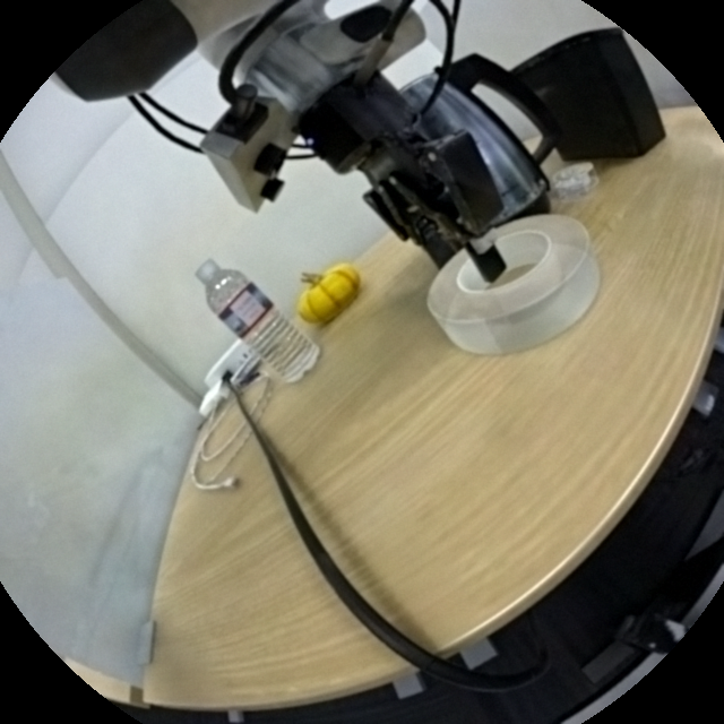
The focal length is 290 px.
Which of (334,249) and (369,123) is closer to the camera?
(369,123)

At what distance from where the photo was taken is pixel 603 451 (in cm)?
8.4

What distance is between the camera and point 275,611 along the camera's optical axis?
0.413 feet

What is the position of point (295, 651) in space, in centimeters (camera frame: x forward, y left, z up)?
(9.7, 3.5, -15.3)

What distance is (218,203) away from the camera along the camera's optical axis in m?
0.599

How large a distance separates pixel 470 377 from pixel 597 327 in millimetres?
83

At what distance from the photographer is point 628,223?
140 mm

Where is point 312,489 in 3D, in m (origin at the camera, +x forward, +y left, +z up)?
(0.194, 0.035, -0.091)

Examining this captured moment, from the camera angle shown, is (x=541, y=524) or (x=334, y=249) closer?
(x=541, y=524)

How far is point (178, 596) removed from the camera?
0.190 m

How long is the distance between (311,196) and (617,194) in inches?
26.47

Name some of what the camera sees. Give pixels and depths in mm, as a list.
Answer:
- clear plastic water bottle (277, 336): 334 mm
- black power cable (450, 673): 58 mm
- white power adapter (222, 391): 598 mm

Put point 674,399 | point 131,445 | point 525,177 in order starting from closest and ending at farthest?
point 674,399 < point 525,177 < point 131,445

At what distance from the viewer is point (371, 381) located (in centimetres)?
24.5

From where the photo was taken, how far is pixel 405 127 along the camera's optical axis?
0.135m

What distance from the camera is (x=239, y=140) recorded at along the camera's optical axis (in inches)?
3.51

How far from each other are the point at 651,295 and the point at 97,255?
101.3 cm

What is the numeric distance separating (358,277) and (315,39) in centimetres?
36.3
